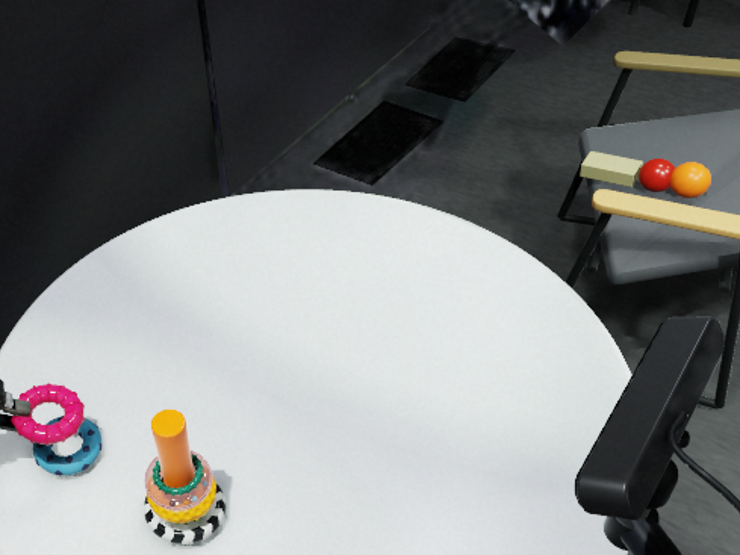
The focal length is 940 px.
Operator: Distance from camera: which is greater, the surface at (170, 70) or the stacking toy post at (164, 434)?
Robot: The surface at (170, 70)
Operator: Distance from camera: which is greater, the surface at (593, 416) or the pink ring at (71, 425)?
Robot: The surface at (593, 416)
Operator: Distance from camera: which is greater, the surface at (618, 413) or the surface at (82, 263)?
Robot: The surface at (82, 263)
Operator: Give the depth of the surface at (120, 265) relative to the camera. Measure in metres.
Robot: Around 1.50 metres
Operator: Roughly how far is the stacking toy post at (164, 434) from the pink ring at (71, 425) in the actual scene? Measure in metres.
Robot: Around 0.18 metres
